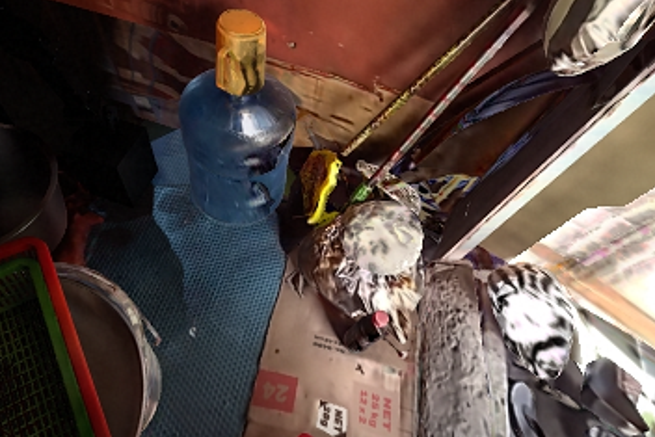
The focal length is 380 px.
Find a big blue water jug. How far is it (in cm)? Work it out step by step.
Location: (224, 147)
Edge pixels: (184, 146), (291, 146)
Size in the image = 291 − 184 = 107 px
Real size ≈ 23.7 cm
Distance from the camera = focal length × real size / size in the image = 380 × 23.7 / 107 = 84.2 cm
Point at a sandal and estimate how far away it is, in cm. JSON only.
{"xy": [533, 436], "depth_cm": 85.7}
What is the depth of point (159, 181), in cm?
110.9
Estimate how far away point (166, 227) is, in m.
1.033
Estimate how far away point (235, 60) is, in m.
0.701
